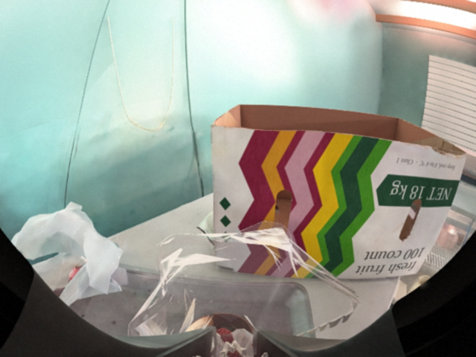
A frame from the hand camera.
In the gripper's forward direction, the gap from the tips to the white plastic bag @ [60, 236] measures 10.2 centimetres.
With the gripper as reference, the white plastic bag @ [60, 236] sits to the left.
